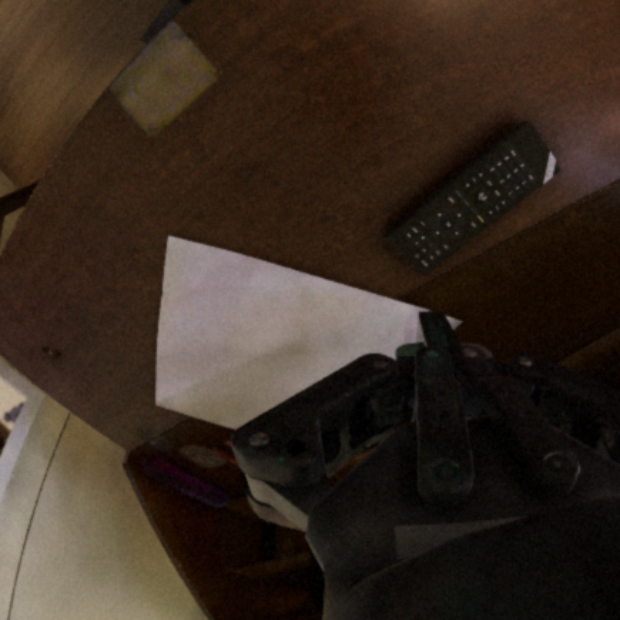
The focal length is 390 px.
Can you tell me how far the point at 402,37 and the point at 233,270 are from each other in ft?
0.832

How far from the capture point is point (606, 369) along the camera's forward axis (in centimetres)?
43.9

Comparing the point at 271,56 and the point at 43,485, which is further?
the point at 43,485

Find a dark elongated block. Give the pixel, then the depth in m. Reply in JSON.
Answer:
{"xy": [442, 223], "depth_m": 0.309}

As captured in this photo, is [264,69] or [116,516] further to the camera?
[116,516]

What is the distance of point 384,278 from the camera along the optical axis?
14.55 inches

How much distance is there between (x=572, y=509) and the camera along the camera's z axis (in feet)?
0.116

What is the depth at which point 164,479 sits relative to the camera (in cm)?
59.0

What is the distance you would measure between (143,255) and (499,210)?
334mm

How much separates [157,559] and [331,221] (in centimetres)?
105.7

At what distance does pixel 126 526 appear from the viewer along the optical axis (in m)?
0.879

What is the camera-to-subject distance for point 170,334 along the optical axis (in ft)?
1.367

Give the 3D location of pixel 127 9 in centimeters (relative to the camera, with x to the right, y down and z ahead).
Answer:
(-53.6, -83.2, 77.6)

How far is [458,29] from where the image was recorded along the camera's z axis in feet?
0.755

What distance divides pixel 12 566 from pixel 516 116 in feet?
3.804

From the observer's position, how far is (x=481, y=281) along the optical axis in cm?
36.6

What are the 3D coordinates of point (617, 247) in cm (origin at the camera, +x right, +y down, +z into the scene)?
(33.3, -7.7, 32.6)

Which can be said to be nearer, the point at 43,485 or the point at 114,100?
the point at 114,100
